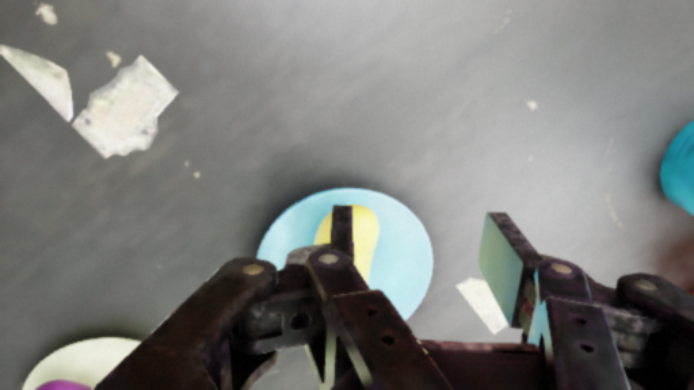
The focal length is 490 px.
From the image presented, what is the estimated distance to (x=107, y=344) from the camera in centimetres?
26.6

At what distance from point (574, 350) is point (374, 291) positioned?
1.53 inches

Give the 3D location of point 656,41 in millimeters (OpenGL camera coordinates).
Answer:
(169, 84, -266)

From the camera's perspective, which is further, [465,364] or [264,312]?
[264,312]

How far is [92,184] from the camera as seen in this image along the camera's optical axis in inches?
9.58

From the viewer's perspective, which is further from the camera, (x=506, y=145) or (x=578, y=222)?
(x=578, y=222)

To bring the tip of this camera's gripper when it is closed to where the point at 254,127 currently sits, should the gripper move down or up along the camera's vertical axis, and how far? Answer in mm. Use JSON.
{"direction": "up", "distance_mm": 47}

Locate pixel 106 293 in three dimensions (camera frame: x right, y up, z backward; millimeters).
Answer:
(-131, -53, -265)

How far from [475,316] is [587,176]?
4.31 inches

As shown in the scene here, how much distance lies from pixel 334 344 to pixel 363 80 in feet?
0.562

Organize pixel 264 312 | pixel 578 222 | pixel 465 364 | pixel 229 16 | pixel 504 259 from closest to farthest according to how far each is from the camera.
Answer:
pixel 465 364, pixel 264 312, pixel 504 259, pixel 229 16, pixel 578 222

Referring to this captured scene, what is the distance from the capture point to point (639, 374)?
123mm

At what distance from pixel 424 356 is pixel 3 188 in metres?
0.239

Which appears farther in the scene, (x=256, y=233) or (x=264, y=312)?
(x=256, y=233)

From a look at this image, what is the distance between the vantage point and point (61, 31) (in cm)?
21.8

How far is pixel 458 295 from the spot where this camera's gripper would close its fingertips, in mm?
147

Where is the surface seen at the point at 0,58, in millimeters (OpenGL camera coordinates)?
(-155, 61, -218)

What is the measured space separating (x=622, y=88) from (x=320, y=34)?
17.2 centimetres

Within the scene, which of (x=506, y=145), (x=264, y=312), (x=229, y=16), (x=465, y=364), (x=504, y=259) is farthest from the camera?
(x=506, y=145)

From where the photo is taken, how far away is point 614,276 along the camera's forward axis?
1.044 ft

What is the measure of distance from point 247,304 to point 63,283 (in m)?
0.199

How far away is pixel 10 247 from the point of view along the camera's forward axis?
0.247 meters

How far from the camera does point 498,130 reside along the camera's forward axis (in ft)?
0.882

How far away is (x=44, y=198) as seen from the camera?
9.52 inches

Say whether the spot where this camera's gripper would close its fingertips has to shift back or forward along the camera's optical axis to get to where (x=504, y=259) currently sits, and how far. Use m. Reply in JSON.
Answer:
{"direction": "back", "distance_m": 0.026}

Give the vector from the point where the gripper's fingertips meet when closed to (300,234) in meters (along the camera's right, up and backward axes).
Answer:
(-0.049, -0.008, -0.088)

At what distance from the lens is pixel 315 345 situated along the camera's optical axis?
0.126 meters
